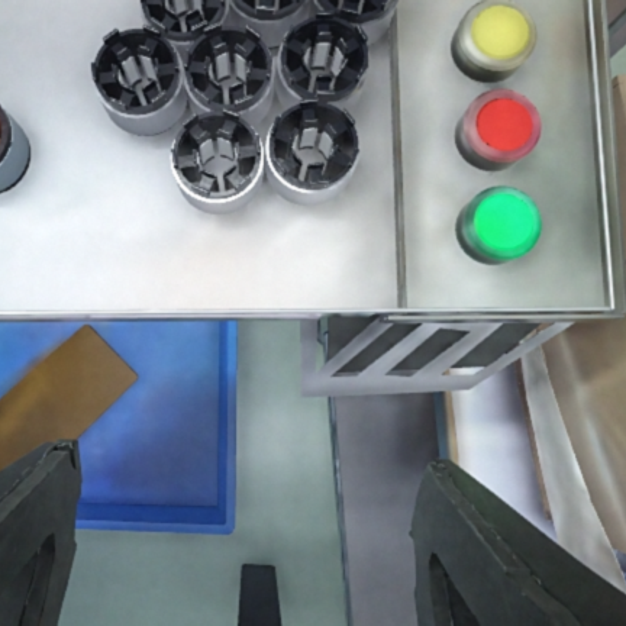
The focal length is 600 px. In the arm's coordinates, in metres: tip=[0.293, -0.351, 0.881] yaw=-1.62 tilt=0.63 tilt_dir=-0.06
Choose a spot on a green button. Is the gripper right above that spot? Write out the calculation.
Green button: at (499, 215)
Going straight down, the gripper lands at: (253, 389)
Gap right in the picture: about 0.091 m
Gap up in the picture: about 0.084 m
Picture right, in the arm's axes = (cos(yaw), sin(yaw)) = (cos(-1.62), sin(-1.62)) = (-0.049, -0.999)
Picture up, in the arm's axes = (-sin(yaw), cos(yaw)) = (0.999, -0.049)
Move = gap right * picture right + gap up * picture up = 0.091 * (-0.049, -0.999) + 0.084 * (0.999, -0.049) = (0.079, -0.095) m
Goal = tip + move = (0.293, -0.351) + (0.079, -0.095) = (0.372, -0.446) m
Length of the move = sqrt(0.079^2 + (-0.095)^2) = 0.124 m
Lined up (within 0.02 m)? 0.124 >= 0.02, so no
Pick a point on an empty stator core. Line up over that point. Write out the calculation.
Empty stator core: at (218, 55)
Going straight down, the gripper lands at: (253, 389)
Gap right in the picture: about -0.018 m
Gap up in the picture: about 0.140 m
Picture right, in the arm's axes = (cos(yaw), sin(yaw)) = (cos(-1.62), sin(-1.62)) = (-0.049, -0.999)
Picture up, in the arm's axes = (-sin(yaw), cos(yaw)) = (0.999, -0.049)
Move = gap right * picture right + gap up * picture up = -0.018 * (-0.049, -0.999) + 0.140 * (0.999, -0.049) = (0.141, 0.011) m
Goal = tip + move = (0.293, -0.351) + (0.141, 0.011) = (0.434, -0.340) m
Length of the move = sqrt(0.141^2 + 0.011^2) = 0.141 m
Lined up to begin with (within 0.02 m)? 0.141 >= 0.02, so no
